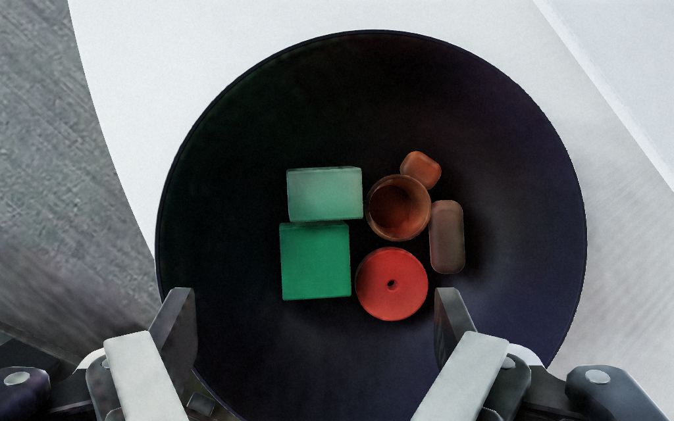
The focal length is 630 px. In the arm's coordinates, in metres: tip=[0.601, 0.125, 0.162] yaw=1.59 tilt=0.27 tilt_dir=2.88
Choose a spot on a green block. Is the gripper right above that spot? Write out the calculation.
Green block: pixel (304, 260)
Spot straight below the gripper: (306, 259)
Error right in the picture ≈ -0.001 m
Error up in the picture ≈ 0.000 m
Picture right, in the arm's axes = (cos(yaw), sin(yaw)) = (cos(1.59), sin(1.59)) = (-0.019, 1.000)
Picture up, in the arm's axes = (-sin(yaw), cos(yaw)) = (-1.000, -0.019)
Move = error right × picture right + error up × picture up = -0.001 × (-0.019, 1.000) + 0.000 × (-1.000, -0.019) = (0.000, -0.001) m
Target = tip + move = (0.601, 0.125) + (0.000, -0.001) = (0.601, 0.124) m
Length of the move = √(0.000² + (-0.001)²) = 0.001 m
Lined up (within 0.02 m)? 0.001 < 0.02, so yes
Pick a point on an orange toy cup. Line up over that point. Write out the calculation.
Orange toy cup: pixel (396, 208)
Spot straight below the gripper: (306, 259)
Error right in the picture ≈ 0.044 m
Error up in the picture ≈ 0.021 m
Picture right, in the arm's axes = (cos(yaw), sin(yaw)) = (cos(1.59), sin(1.59)) = (-0.019, 1.000)
Picture up, in the arm's axes = (-sin(yaw), cos(yaw)) = (-1.000, -0.019)
Move = error right × picture right + error up × picture up = 0.044 × (-0.019, 1.000) + 0.021 × (-1.000, -0.019) = (-0.022, 0.044) m
Target = tip + move = (0.601, 0.125) + (-0.022, 0.044) = (0.579, 0.169) m
Length of the move = √((-0.022)² + 0.044²) = 0.049 m
Already lined up (within 0.02 m)? 0.049 ≥ 0.02, so no
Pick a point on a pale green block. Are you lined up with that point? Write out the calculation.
Pale green block: pixel (341, 184)
Spot straight below the gripper: (306, 259)
Error right in the picture ≈ 0.015 m
Error up in the picture ≈ 0.035 m
Picture right, in the arm's axes = (cos(yaw), sin(yaw)) = (cos(1.59), sin(1.59)) = (-0.019, 1.000)
Picture up, in the arm's axes = (-sin(yaw), cos(yaw)) = (-1.000, -0.019)
Move = error right × picture right + error up × picture up = 0.015 × (-0.019, 1.000) + 0.035 × (-1.000, -0.019) = (-0.035, 0.014) m
Target = tip + move = (0.601, 0.125) + (-0.035, 0.014) = (0.566, 0.139) m
Length of the move = √((-0.035)² + 0.014²) = 0.038 m
Lined up (within 0.02 m)? 0.038 ≥ 0.02, so no
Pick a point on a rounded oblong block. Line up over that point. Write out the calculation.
Rounded oblong block: pixel (446, 229)
Spot straight below the gripper: (306, 259)
Error right in the picture ≈ 0.063 m
Error up in the picture ≈ 0.013 m
Picture right, in the arm's axes = (cos(yaw), sin(yaw)) = (cos(1.59), sin(1.59)) = (-0.019, 1.000)
Picture up, in the arm's axes = (-sin(yaw), cos(yaw)) = (-1.000, -0.019)
Move = error right × picture right + error up × picture up = 0.063 × (-0.019, 1.000) + 0.013 × (-1.000, -0.019) = (-0.014, 0.063) m
Target = tip + move = (0.601, 0.125) + (-0.014, 0.063) = (0.587, 0.188) m
Length of the move = √((-0.014)² + 0.063²) = 0.065 m
Already lined up (within 0.02 m)? 0.065 ≥ 0.02, so no
